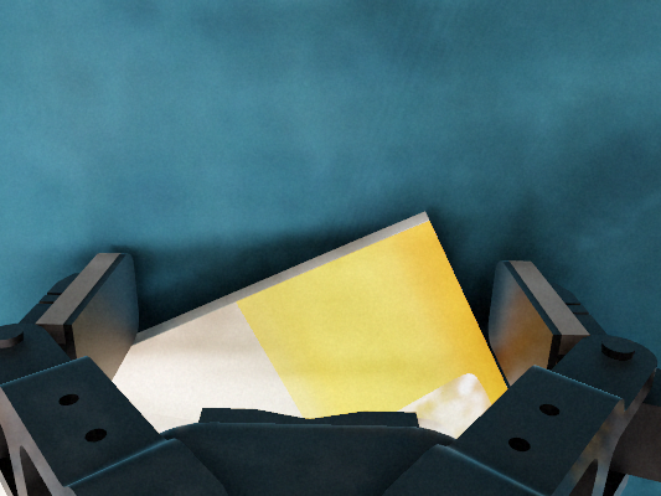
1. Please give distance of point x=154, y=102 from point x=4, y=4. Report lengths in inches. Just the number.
1.4
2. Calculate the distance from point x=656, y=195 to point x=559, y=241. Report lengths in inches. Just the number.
0.9
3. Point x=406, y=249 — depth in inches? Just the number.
5.4
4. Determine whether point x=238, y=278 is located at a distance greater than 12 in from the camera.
No
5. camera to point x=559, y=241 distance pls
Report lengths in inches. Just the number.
5.7
